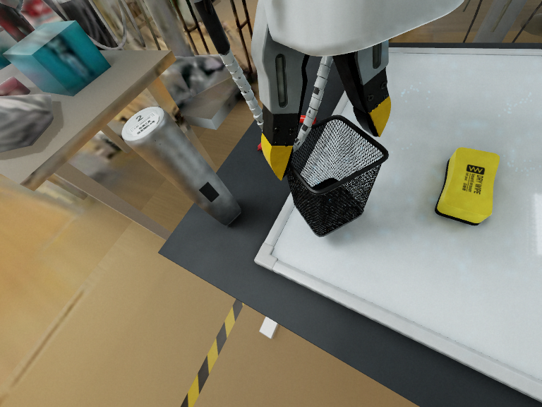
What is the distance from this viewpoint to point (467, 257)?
266 millimetres

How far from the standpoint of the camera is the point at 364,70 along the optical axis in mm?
157

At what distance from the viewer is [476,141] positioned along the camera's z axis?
1.137 feet

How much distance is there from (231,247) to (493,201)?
0.38m

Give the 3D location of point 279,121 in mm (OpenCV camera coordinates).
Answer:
(6, -62, 163)

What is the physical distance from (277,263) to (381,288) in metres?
0.14

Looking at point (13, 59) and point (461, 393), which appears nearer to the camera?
point (461, 393)

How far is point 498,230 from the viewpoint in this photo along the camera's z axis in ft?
0.90

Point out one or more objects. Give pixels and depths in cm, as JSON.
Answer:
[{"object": "teal box", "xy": [56, 51], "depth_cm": 73.7}, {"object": "black mesh pen holder", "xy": [304, 198], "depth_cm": 22.8}, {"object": "yellow eraser", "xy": [478, 167], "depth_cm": 29.5}, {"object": "grey metallic cylinder", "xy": [154, 138], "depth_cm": 20.3}]

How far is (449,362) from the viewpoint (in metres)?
0.23

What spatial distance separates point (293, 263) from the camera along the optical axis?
1.007ft

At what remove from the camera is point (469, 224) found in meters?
0.28

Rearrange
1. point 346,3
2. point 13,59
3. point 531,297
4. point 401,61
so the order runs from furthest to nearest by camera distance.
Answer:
point 13,59
point 401,61
point 531,297
point 346,3

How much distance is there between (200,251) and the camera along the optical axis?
1.175ft

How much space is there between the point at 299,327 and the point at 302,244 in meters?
0.11

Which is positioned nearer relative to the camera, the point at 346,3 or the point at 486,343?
the point at 346,3

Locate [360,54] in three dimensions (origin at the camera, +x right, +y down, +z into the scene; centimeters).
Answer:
(6.2, -10.3, 14.8)

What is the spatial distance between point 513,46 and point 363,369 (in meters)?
0.69
